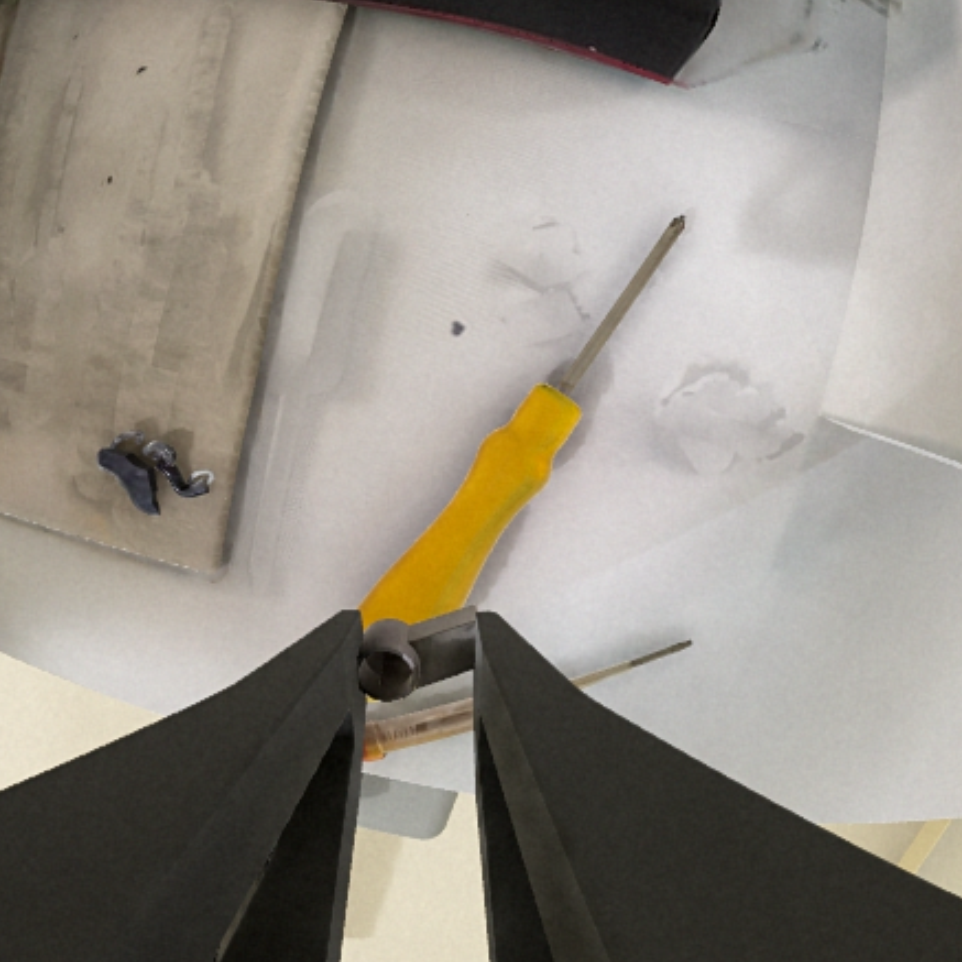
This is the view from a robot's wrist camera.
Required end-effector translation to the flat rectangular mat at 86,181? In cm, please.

It needs 12 cm left, 8 cm up and 12 cm forward.

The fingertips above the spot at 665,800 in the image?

Yes.

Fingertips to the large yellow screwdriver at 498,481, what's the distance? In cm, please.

Around 9 cm to the large yellow screwdriver at 498,481.

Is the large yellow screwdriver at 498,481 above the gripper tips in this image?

Yes.

